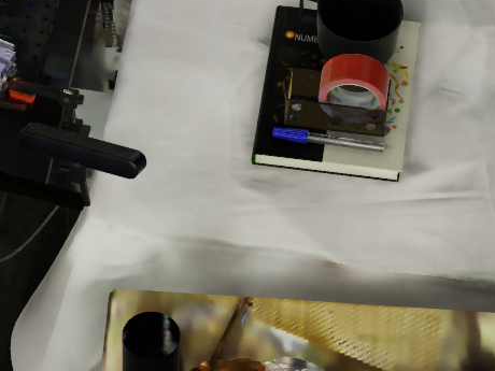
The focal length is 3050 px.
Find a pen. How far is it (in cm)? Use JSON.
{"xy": [301, 133], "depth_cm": 436.8}
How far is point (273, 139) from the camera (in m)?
4.382
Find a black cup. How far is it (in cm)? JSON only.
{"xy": [348, 8], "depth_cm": 452.0}
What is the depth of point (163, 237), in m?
4.296
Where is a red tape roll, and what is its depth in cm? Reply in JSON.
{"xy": [364, 71], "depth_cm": 432.9}
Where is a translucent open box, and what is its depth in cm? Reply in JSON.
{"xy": [345, 117], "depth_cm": 437.3}
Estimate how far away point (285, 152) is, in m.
4.369
